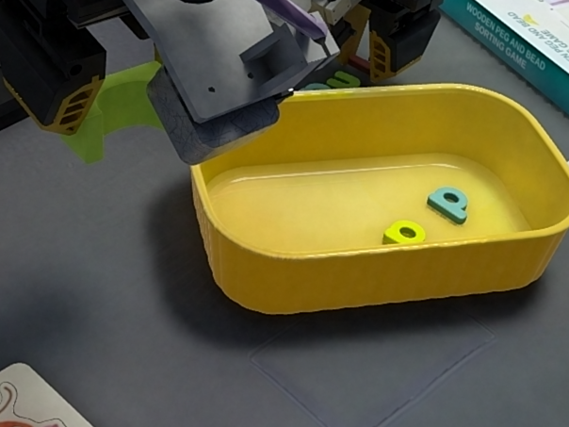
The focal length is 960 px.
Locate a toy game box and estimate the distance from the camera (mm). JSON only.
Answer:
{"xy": [525, 14], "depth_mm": 824}

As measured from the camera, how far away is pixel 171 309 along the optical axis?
0.574 metres

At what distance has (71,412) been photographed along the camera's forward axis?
0.504 metres

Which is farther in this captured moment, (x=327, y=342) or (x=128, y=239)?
(x=128, y=239)

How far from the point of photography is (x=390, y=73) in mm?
737

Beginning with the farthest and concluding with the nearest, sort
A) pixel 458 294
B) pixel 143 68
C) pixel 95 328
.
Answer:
pixel 458 294 > pixel 95 328 > pixel 143 68

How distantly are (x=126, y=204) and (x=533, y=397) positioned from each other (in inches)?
11.25

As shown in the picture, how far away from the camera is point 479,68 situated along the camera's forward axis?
2.670ft

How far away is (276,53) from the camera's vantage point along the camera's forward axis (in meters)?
0.392

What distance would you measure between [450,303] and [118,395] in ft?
0.706

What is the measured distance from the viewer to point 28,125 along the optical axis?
2.269ft

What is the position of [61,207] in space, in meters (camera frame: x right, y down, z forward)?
(-0.147, -0.004, 0.631)

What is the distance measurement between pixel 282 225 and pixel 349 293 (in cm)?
8.6

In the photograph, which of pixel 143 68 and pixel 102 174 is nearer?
pixel 143 68

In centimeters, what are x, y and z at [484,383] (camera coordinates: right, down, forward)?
(11.6, 9.8, 55.8)

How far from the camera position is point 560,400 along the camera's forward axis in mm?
555

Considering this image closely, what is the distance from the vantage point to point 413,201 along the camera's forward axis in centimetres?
66.9

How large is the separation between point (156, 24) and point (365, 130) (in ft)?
1.028
